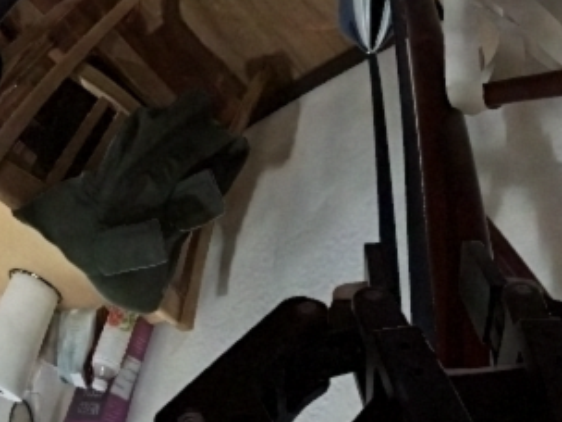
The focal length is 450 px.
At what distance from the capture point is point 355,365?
12.1cm

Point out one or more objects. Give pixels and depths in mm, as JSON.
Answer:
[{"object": "dark green jacket", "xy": [104, 234], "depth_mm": 611}, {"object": "chair", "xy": [121, 73], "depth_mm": 933}, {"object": "paper towel roll", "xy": [24, 326], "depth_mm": 932}]

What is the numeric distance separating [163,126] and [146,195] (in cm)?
11.2

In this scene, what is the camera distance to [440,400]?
0.074m

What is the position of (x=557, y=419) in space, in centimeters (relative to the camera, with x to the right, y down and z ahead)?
(4.8, 3.8, 6.4)

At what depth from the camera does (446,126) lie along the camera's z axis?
0.310 meters

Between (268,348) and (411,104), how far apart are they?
0.200 metres

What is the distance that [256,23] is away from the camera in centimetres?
124.7

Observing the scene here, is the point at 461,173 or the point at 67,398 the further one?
the point at 67,398

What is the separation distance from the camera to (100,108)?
801 mm

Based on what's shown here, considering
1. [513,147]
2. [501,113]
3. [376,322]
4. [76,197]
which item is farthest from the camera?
[501,113]

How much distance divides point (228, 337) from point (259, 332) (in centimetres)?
78.1

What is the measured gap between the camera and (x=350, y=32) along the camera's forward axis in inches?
23.78

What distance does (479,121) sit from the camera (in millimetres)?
724

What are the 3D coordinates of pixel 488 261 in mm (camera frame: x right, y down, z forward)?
(69, 17, 140)

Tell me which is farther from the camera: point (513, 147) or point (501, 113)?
point (501, 113)

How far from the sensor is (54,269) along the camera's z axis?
0.958 meters

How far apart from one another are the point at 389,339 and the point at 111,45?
99.1 cm
